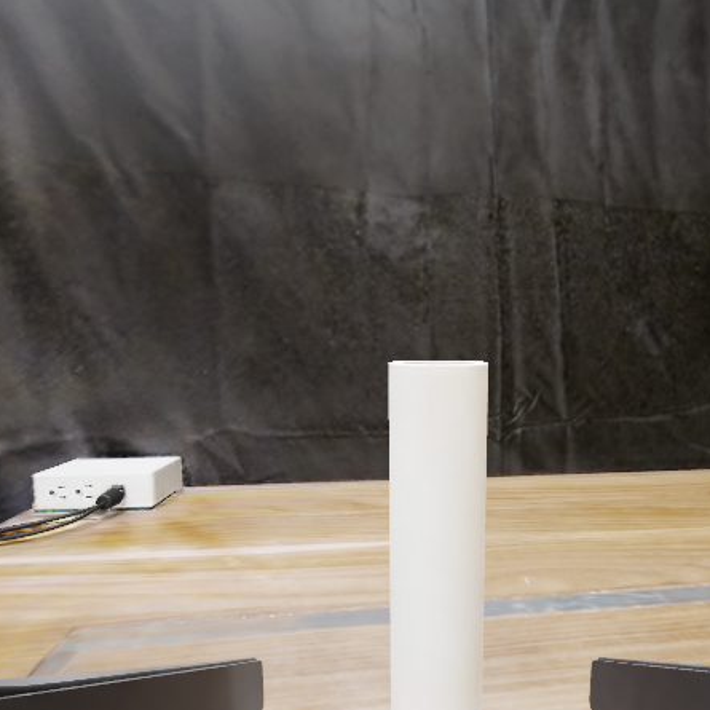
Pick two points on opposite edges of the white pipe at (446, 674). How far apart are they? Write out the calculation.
Real size ≈ 2.5 cm
Endpoints: (390, 674), (481, 674)
Size in pixels = 481 - 390 = 91 px
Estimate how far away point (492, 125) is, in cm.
51.6
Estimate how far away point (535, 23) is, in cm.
51.5
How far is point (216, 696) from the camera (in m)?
0.060
